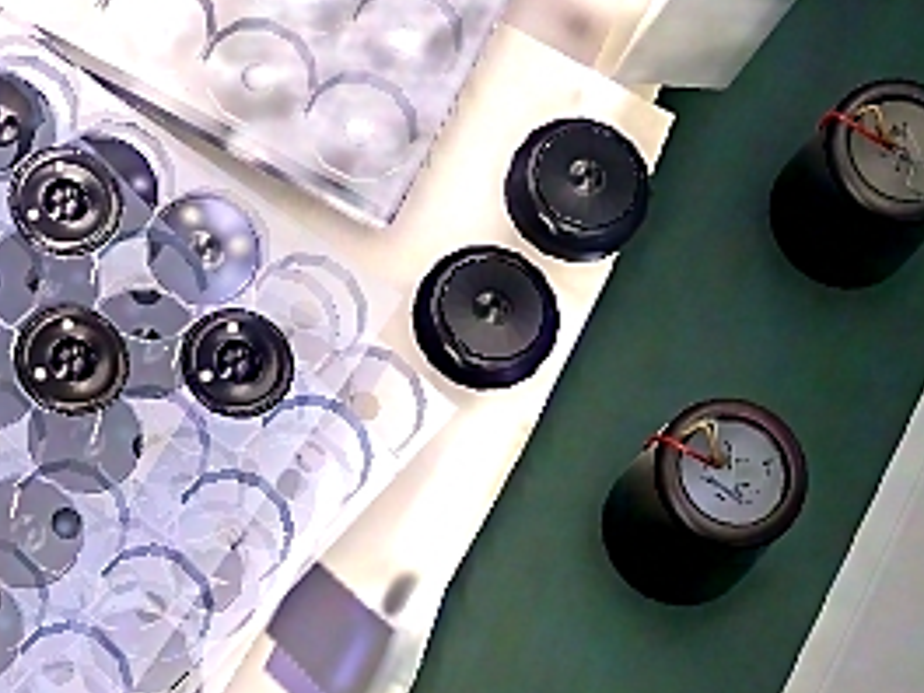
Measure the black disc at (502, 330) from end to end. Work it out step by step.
Physical size ≈ 5.8 cm
Edge pixels: (430, 273), (542, 362)
Size in the image = √((542 − 430)² + (362 − 273)²) = 143 px
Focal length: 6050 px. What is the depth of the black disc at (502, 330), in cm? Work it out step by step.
Distance from the camera = focal length × physical size ÷ size in the image = 6050 × 5.8 ÷ 143 = 245.4 cm
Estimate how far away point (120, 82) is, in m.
2.434
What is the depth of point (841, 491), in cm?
247.8
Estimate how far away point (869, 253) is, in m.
2.464
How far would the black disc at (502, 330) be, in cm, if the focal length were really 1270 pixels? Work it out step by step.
Distance from the camera = focal length × physical size ÷ size in the image = 1270 × 5.8 ÷ 143 = 51.5 cm
